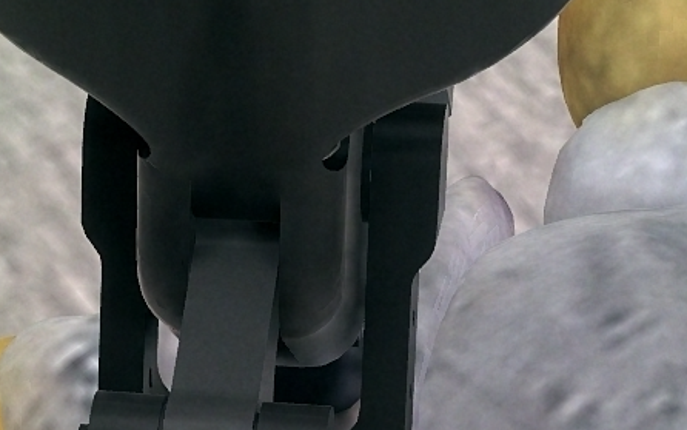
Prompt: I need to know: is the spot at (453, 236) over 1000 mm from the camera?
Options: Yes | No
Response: No

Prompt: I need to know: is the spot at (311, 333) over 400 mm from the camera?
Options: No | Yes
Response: Yes

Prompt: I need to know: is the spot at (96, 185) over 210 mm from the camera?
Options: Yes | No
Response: Yes

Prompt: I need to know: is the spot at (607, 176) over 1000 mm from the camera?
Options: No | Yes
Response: No

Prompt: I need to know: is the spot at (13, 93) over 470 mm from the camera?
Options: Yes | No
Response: Yes

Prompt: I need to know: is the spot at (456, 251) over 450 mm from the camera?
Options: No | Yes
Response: Yes

